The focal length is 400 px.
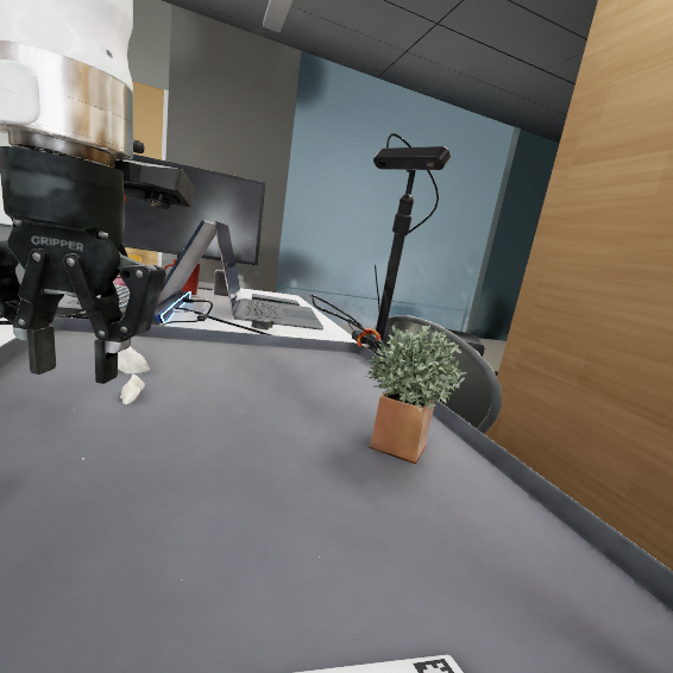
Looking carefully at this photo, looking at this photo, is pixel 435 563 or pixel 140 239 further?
pixel 140 239

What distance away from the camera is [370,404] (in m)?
0.63

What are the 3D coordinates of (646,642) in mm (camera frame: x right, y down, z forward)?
(215, 212, 250)

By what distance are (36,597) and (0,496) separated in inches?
4.68

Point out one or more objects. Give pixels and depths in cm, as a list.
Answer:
- potted plant (398,433): 45.6 cm
- gray laptop (243,308): 126.6 cm

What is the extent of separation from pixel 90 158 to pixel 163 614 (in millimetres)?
308

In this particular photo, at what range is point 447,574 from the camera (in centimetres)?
29.1

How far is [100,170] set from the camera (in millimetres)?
310

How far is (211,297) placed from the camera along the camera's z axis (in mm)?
1439

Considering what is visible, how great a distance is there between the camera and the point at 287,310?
4.446ft

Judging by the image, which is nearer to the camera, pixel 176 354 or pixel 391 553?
pixel 391 553

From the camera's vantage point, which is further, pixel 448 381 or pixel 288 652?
pixel 448 381

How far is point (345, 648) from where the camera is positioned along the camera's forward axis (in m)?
0.22

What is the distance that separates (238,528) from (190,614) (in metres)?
0.08

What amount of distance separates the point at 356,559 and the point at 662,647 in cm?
21.9

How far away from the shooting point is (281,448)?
17.72 inches

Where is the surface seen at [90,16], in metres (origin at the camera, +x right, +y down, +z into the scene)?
(-0.155, -0.203, 0.284)

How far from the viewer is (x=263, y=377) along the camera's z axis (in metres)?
0.68
